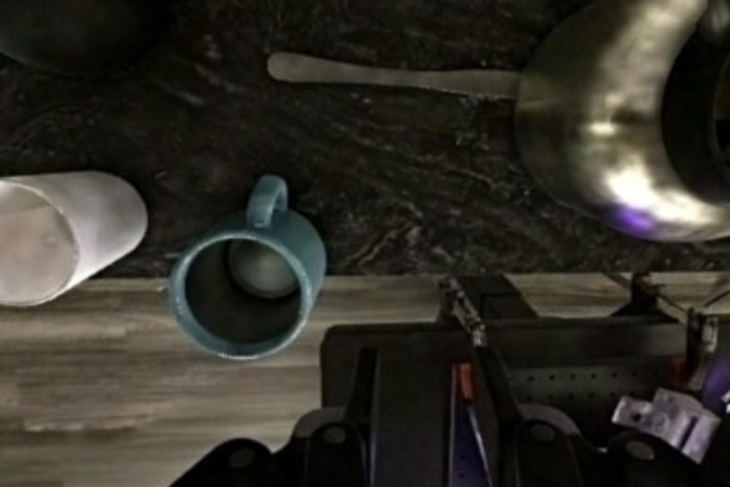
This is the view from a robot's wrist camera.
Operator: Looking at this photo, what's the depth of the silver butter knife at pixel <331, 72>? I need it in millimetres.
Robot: 299 millimeters
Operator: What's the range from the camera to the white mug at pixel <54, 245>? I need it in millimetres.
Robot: 292 millimeters
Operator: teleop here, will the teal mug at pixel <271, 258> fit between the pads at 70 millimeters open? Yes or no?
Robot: no
